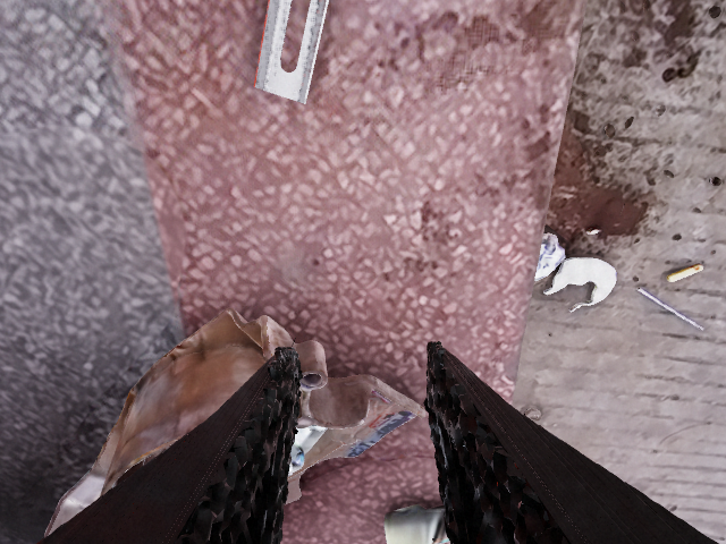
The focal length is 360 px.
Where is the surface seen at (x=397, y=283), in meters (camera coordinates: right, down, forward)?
(0.018, 0.006, 0.185)

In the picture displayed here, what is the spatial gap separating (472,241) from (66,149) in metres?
0.191

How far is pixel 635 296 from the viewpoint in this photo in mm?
389

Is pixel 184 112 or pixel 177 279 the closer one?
pixel 184 112

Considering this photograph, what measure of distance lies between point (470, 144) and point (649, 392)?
0.459m

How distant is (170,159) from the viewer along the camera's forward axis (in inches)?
6.47

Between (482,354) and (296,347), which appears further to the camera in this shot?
(482,354)

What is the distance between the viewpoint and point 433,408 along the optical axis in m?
0.090

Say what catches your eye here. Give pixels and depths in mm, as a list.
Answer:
- slotted silver metal strip (271, 49): 147 mm
- curved white scrap (591, 266): 362 mm

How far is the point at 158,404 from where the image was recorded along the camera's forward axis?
156mm

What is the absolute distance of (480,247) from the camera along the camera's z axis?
0.582ft

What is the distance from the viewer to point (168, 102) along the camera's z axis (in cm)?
15.6

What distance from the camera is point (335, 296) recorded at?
0.618 feet

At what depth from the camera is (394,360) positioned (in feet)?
0.664

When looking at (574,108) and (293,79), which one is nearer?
(293,79)

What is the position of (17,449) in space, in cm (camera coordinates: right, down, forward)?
(-22.0, 11.3, 23.2)

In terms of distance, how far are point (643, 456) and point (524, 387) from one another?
0.214 metres

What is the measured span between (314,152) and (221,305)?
93 mm
